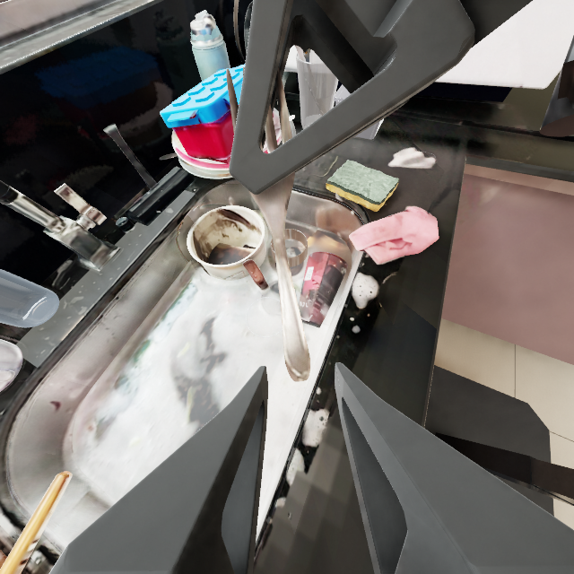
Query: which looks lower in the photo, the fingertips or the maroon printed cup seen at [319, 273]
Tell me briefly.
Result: In the photo, the fingertips appear lower than the maroon printed cup seen at [319, 273].
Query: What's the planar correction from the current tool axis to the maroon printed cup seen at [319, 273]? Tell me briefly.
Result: Move the gripper 5cm right and 5cm down.
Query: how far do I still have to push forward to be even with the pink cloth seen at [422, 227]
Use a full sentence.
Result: Only counting the approach direction, the pink cloth seen at [422, 227] is forward of the fingertip plane by 28cm.
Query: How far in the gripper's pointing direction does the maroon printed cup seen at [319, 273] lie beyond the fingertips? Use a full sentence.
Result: Moving straight along its axis, the tool tip reaches the level of the maroon printed cup seen at [319, 273] after 31cm.
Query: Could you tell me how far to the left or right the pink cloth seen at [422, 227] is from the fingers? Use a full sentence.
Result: To line the gripper up with the pink cloth seen at [422, 227], it needs to move 21cm right.
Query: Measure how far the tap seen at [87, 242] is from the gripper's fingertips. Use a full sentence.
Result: The tap seen at [87, 242] is located 40cm from the end effector's fingertips.
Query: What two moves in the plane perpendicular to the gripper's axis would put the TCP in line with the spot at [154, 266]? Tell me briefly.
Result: You'd move 26cm left and 4cm down.
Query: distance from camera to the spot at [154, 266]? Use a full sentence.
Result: The range from the camera to the spot at [154, 266] is 40cm.
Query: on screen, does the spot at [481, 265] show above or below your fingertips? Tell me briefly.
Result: The spot at [481, 265] appears above the fingertips in the image.
